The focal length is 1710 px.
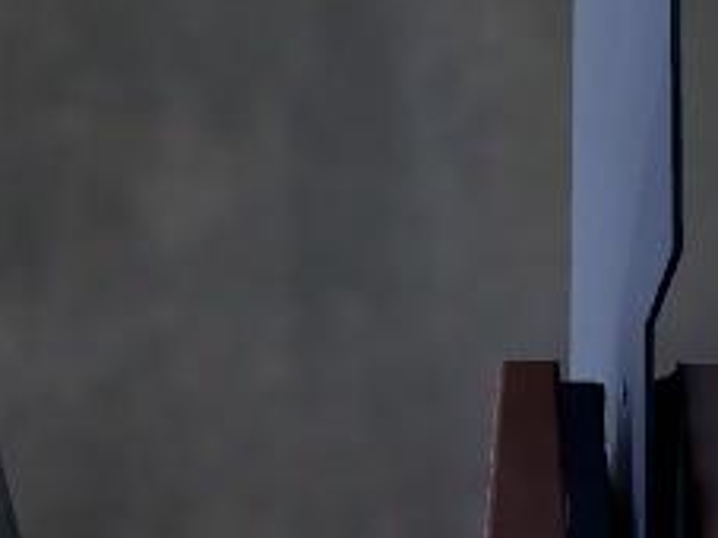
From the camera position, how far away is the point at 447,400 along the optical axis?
76.8 centimetres

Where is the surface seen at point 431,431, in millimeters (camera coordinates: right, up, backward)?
(33, -74, -776)

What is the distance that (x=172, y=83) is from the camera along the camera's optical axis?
0.684 meters

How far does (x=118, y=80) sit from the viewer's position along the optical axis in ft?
2.239

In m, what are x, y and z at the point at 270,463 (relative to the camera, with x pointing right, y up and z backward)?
(-0.040, -0.088, -0.778)

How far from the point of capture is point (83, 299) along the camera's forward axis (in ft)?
2.395

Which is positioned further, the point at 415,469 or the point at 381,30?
the point at 415,469

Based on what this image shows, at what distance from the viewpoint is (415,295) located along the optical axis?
0.740 metres

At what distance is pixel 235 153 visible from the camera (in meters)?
0.701

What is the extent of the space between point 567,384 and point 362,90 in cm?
57.4

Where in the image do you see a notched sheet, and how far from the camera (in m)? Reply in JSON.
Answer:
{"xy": [631, 58], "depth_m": 0.126}

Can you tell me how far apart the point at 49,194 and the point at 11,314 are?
60mm

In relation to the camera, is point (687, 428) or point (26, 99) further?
point (26, 99)

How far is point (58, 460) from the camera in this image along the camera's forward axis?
0.770 m

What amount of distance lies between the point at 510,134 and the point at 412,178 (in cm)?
4.5

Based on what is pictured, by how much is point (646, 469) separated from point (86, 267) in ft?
2.065

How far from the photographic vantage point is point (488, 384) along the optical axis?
2.510 ft

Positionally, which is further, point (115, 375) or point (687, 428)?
point (115, 375)
